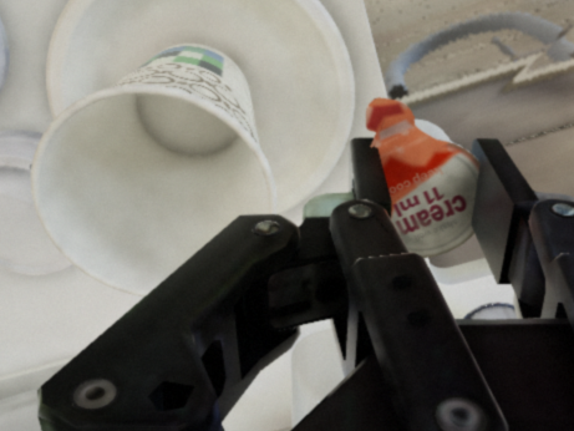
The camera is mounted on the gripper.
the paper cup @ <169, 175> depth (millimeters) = 322
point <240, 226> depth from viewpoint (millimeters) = 121
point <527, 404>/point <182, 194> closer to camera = point <527, 404>
